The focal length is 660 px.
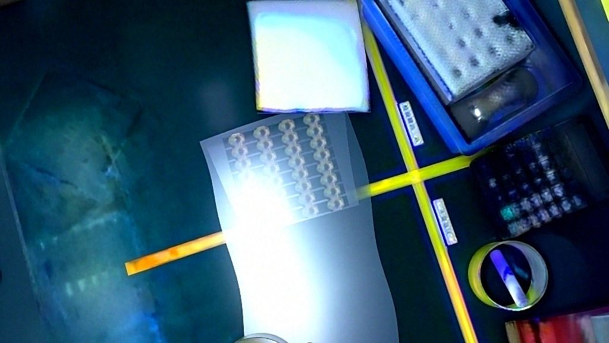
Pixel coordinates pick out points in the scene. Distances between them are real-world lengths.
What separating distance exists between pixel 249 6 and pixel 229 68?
0.288 feet

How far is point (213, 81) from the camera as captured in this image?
2.920ft

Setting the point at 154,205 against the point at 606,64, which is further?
the point at 154,205

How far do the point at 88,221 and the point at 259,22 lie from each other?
0.348 metres

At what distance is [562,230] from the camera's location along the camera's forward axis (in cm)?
85.4

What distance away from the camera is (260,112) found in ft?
2.855

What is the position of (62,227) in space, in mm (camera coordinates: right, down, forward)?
(-318, 74, 865)

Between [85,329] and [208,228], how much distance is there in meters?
0.202

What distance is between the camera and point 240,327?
2.767 ft

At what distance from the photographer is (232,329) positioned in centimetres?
84.3

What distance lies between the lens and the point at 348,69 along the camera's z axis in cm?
87.8

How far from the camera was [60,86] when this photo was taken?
893mm

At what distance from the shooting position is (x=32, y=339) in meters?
1.606

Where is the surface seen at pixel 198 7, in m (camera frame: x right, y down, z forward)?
(-0.146, -0.225, 0.905)

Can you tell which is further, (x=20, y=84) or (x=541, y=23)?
(x=20, y=84)

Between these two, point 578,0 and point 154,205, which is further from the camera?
point 154,205

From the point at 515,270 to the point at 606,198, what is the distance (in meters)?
0.145
